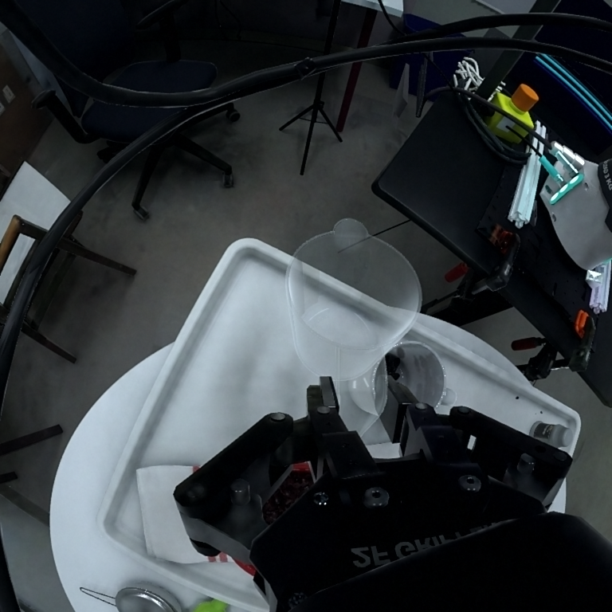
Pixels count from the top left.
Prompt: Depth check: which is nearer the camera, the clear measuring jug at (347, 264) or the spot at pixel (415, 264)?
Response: the clear measuring jug at (347, 264)

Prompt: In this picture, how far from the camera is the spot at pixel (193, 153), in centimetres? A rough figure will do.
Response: 110 centimetres

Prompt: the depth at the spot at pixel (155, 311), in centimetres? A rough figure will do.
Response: 107 centimetres

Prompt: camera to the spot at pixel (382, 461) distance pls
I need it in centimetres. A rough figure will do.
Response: 9 centimetres

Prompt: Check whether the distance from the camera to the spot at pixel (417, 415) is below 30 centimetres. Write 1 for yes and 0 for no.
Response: 1

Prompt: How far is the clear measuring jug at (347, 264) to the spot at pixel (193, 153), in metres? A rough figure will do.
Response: 1.17 metres

